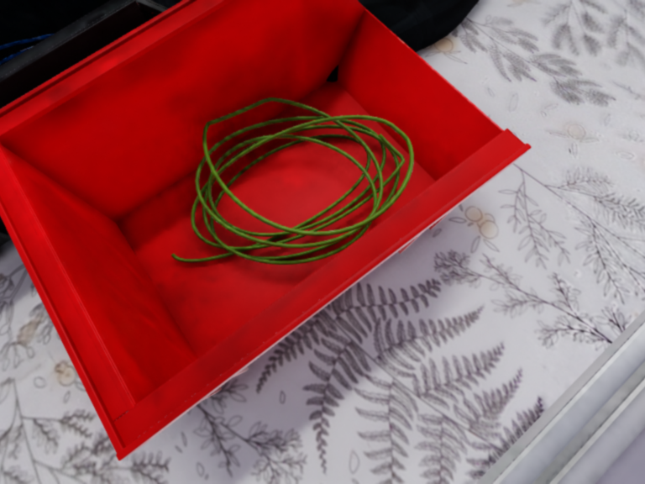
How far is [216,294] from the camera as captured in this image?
0.569 ft

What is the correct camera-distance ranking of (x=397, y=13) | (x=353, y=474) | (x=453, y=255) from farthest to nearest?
1. (x=397, y=13)
2. (x=453, y=255)
3. (x=353, y=474)

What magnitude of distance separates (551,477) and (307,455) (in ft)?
0.462

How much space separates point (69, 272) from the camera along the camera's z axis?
0.334 feet

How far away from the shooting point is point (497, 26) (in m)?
0.230

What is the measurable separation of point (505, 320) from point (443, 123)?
98mm

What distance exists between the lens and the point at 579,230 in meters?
0.190

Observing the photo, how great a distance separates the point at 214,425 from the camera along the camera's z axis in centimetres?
15.9

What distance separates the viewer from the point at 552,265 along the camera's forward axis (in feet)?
0.605

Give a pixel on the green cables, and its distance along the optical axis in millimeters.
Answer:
[238,252], 169 millimeters

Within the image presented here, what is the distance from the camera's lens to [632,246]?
0.188 m

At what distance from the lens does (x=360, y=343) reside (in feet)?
0.562

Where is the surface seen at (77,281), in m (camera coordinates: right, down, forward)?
(-0.076, 0.012, 0.104)

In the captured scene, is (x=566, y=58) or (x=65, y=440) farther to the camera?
(x=566, y=58)

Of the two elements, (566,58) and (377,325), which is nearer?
(377,325)

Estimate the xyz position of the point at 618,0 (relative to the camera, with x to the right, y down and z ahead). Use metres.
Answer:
(0.179, -0.147, 0.237)

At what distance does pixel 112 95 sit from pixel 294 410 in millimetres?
151

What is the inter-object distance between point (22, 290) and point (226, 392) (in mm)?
122
